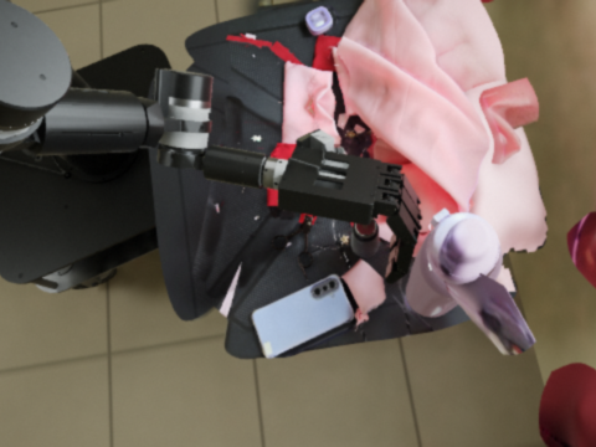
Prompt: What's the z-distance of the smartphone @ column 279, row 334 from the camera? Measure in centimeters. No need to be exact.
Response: 88 centimeters

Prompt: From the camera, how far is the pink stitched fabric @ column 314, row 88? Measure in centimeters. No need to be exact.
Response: 99 centimeters

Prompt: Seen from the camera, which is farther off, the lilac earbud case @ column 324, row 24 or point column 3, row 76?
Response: The lilac earbud case @ column 324, row 24

